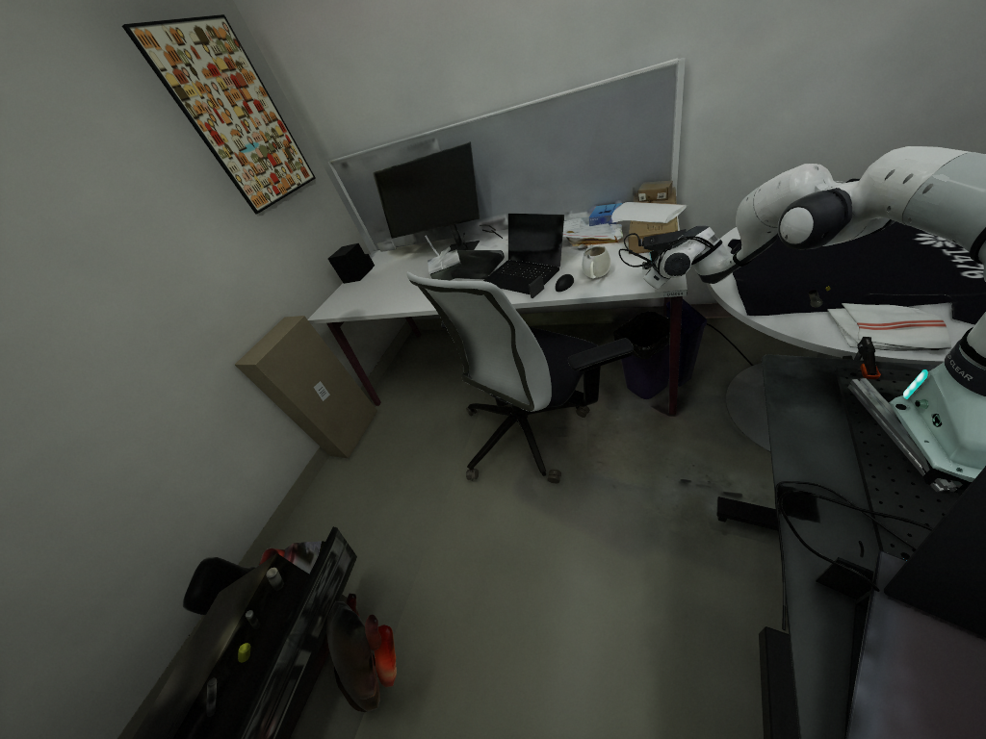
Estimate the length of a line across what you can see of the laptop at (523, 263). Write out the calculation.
True size ≈ 36.9 cm
Endpoints: (517, 292), (534, 213)
Size in pixels = √((534 - 517)² + (292 - 213)²) = 81 px
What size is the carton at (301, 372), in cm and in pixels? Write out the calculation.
True size ≈ 80.0 cm
Endpoints: (264, 335), (363, 433)
Size in pixels = √((363 - 264)² + (433 - 335)²) = 139 px
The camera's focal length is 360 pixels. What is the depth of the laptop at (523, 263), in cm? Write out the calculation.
Depth = focal length × true size / size in pixels = 360 × 36.9 / 81 = 164.0 cm
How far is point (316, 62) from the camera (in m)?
1.774
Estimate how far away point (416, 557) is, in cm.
160.7
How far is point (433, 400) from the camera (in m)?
2.309
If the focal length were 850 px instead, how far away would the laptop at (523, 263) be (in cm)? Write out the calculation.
Depth = focal length × true size / size in pixels = 850 × 36.9 / 81 = 387.2 cm
